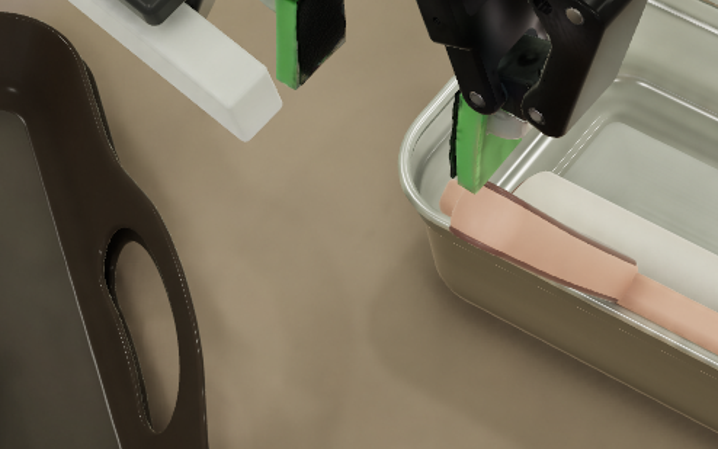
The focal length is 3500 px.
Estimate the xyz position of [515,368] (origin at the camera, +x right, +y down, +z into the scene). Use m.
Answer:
(0.052, 0.048, 1.158)

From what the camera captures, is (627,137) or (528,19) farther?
(627,137)

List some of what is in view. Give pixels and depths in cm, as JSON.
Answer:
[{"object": "lint roller", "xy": [555, 237], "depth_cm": 103.3}]

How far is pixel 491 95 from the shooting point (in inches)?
36.07

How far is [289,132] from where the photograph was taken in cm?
123.0

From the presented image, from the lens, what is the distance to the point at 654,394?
3.715 ft

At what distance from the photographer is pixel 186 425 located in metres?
1.117

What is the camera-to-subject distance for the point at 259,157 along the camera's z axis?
1225mm

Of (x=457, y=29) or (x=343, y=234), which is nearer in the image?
(x=457, y=29)

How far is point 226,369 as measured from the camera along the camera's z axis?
1.171 metres

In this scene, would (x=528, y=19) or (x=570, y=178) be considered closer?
(x=528, y=19)

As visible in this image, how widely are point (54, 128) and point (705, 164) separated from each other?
22.6cm

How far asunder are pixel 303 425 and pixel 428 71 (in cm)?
15.4

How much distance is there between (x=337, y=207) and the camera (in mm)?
1208

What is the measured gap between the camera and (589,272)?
1.064m

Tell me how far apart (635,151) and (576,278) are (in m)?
0.153

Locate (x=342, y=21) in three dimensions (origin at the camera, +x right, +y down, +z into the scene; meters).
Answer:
(-0.005, -0.057, 0.980)

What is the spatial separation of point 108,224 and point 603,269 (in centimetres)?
19.1
